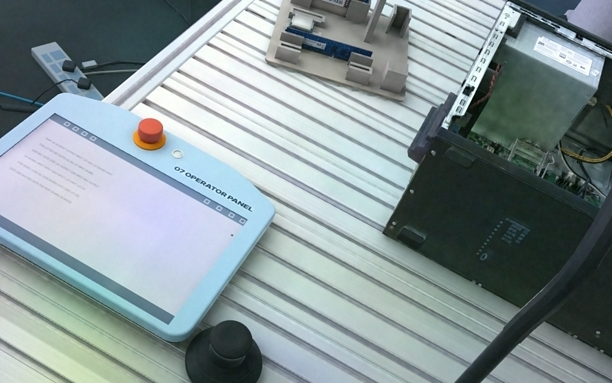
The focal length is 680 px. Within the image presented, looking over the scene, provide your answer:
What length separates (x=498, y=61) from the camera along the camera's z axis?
36.25 inches

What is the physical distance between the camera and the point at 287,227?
0.815 m

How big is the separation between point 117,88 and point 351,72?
334 mm

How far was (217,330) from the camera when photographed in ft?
2.112

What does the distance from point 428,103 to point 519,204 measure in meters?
0.349

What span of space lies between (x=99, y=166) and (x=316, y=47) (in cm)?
41.0

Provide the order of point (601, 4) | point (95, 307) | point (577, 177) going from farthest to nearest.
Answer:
1. point (601, 4)
2. point (577, 177)
3. point (95, 307)

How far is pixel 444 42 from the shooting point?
3.813 feet

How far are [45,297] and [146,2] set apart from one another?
185.0 centimetres

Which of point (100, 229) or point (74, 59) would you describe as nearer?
point (100, 229)

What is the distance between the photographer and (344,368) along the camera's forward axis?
725 millimetres

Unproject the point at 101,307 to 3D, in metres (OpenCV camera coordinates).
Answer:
(-0.209, 0.119, 0.701)

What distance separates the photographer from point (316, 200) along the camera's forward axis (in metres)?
0.855

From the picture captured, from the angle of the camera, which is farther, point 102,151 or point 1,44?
point 1,44

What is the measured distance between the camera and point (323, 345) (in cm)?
72.3

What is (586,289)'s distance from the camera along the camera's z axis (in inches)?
29.90

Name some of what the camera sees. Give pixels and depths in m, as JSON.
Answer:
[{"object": "blue memory module", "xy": [343, 48], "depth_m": 1.027}, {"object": "grey brown parts holder", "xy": [388, 63], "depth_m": 1.011}, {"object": "operator panel", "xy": [150, 206], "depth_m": 0.746}]

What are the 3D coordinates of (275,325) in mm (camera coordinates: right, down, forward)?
(-33, 143, 728)
